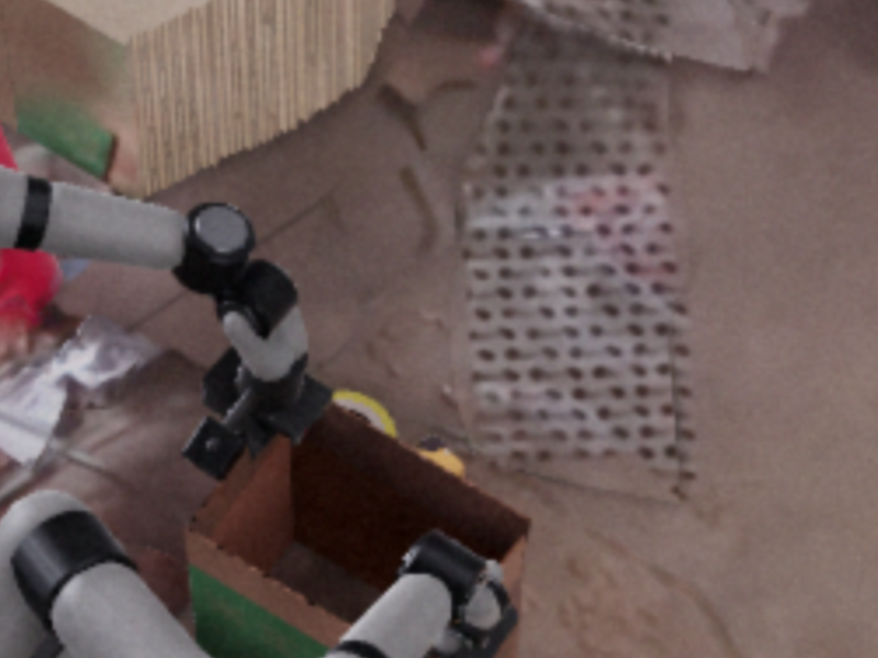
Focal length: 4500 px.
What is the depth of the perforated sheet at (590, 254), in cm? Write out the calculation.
Physical size ~ 22.9 cm
Endpoints: (458, 249), (689, 259)
Size in the image = sqrt((689 - 458)**2 + (259 - 249)**2) = 231 px
Depth = focal length * physical size / size in the image = 4500 * 22.9 / 231 = 446.1 cm
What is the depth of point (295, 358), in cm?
391.6
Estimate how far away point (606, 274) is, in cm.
446.5
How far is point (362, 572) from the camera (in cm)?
426.8
